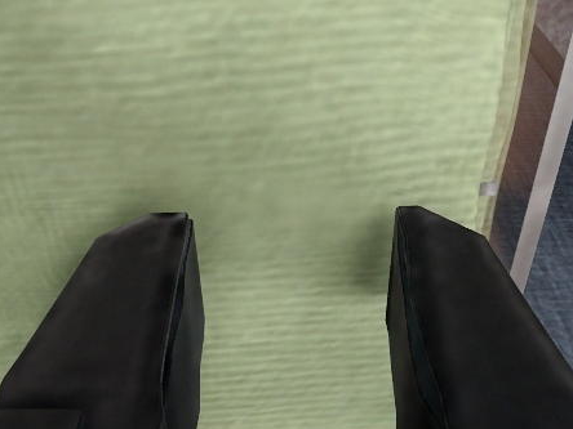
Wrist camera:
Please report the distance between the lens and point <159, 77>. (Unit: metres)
0.09 m.
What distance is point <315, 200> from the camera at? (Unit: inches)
4 in.
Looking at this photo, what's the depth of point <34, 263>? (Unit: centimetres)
10 cm.
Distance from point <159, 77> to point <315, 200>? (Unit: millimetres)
29 mm.
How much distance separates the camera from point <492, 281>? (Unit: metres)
0.08 m.
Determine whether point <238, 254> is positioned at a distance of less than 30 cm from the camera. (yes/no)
Yes.
